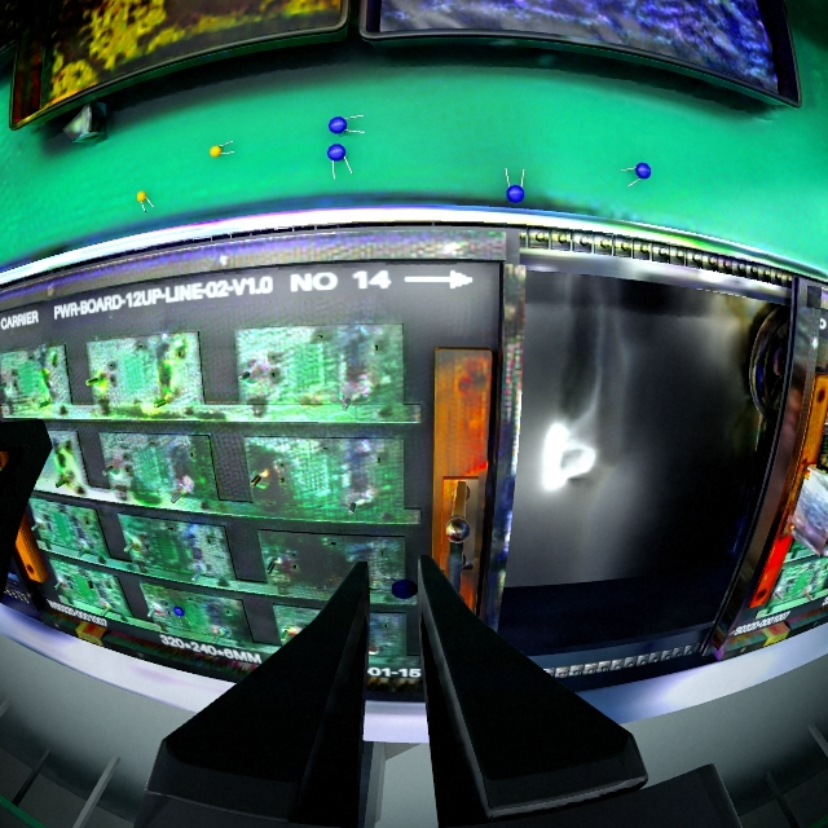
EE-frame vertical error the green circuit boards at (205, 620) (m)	0.100 down
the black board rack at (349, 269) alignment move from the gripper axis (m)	0.016 to the left / 0.073 up
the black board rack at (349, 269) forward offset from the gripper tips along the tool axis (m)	0.078
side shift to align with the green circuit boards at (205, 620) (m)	0.108 to the left
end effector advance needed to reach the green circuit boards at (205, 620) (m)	0.059
